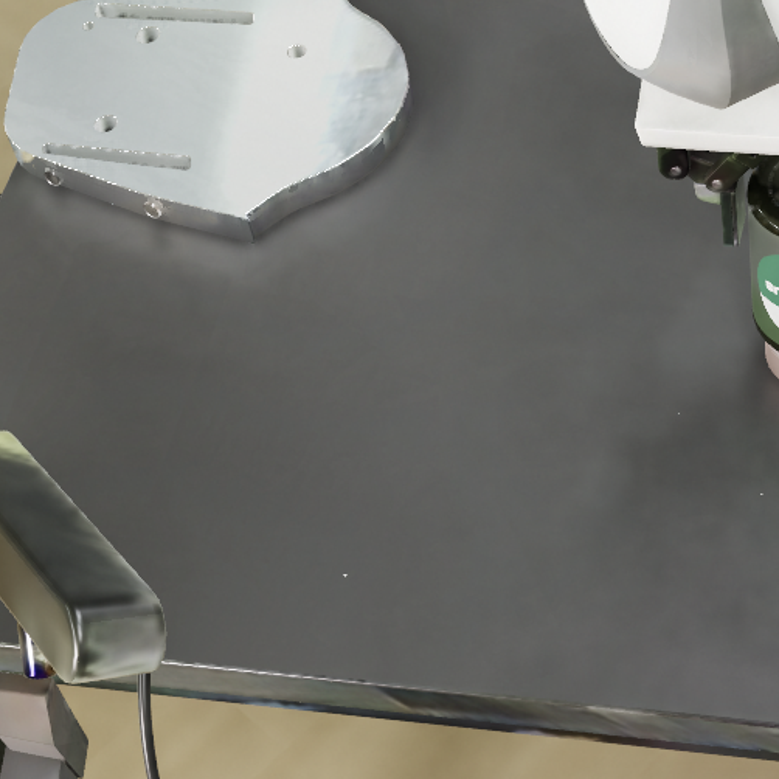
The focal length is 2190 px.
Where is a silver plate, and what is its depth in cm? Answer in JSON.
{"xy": [290, 86], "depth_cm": 119.5}
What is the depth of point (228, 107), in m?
1.189
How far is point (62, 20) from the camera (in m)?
1.252
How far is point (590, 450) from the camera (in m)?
1.033
